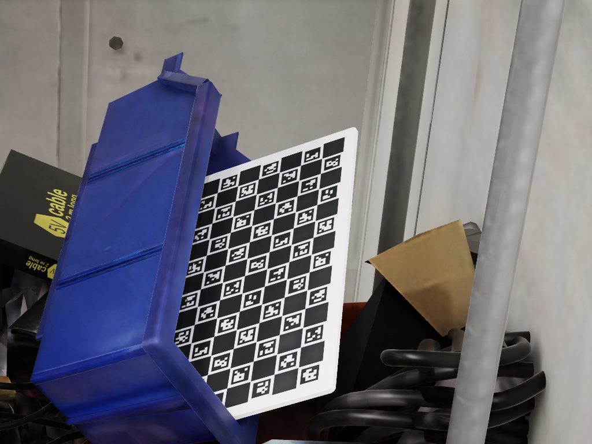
1. Guess how far the blue bin located at <148, 384> is from the lens. No need to be exact.
97 cm
2. Depth to the spot at <579, 203>, please. No need to be exact.
93 cm
3. Which is the closer of the two, the spot at <501, 219> or the spot at <317, 174>?
the spot at <501, 219>
4. Estimate depth: the spot at <389, 34>. No need to be exact.
192 cm
5. Distance between the spot at <579, 203> and the blue bin located at <148, 384> please
No need to be exact.
32 cm
6. Estimate how far from the lens the spot at <111, 235> is. No need to be exact.
106 cm
